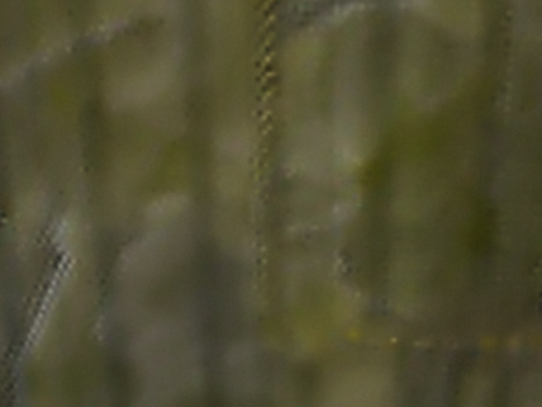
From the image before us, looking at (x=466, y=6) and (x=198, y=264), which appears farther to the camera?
(x=198, y=264)

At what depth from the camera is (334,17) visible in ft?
0.87

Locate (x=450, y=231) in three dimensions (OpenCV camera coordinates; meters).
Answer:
(0.070, 0.011, 0.292)

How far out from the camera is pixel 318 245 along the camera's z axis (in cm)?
29.4

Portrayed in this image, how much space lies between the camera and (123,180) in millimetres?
285

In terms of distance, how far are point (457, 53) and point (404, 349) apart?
12.1 cm

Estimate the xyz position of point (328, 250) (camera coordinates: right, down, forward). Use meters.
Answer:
(0.023, 0.018, 0.294)

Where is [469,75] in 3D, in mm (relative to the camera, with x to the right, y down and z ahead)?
(72, -47, 273)

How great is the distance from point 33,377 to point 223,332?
83 millimetres

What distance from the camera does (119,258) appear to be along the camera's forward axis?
295 millimetres

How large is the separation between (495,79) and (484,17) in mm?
23

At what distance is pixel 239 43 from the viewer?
0.27 meters

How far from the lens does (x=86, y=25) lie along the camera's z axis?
26.7 centimetres

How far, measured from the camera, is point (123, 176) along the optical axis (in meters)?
0.28

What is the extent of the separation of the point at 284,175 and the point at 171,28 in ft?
0.22

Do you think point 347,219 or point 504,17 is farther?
point 347,219

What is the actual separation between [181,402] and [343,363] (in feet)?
0.23

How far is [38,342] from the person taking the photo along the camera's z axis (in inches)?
12.10

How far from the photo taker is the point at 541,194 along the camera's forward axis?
28.7cm

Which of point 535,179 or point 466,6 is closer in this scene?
point 466,6

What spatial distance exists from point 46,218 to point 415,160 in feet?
0.47
